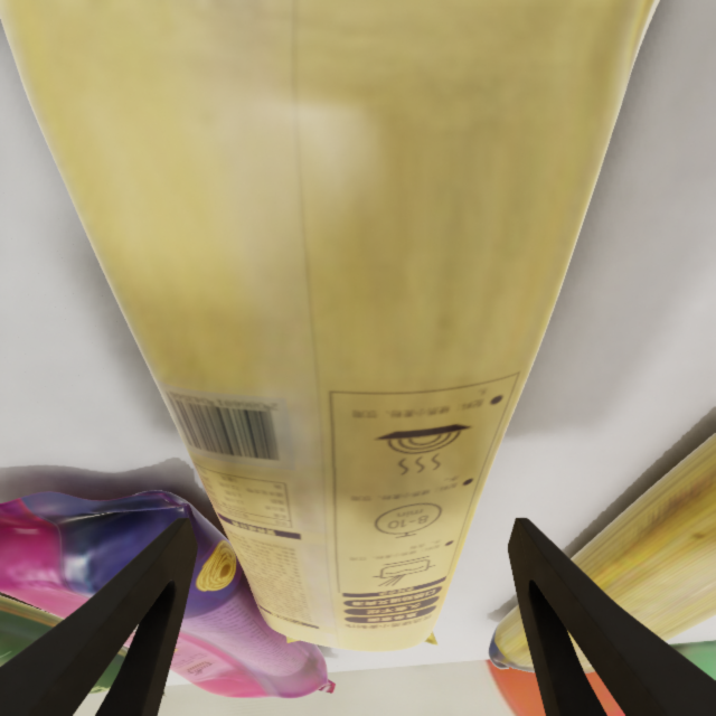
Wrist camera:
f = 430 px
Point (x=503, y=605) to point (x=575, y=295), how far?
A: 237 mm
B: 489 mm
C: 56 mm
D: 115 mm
A

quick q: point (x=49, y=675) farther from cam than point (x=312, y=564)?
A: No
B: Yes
A

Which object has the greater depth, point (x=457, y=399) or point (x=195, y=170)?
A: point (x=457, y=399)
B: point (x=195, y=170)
A

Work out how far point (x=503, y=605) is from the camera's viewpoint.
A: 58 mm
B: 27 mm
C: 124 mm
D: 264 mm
D

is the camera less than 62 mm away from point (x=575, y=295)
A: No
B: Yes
A

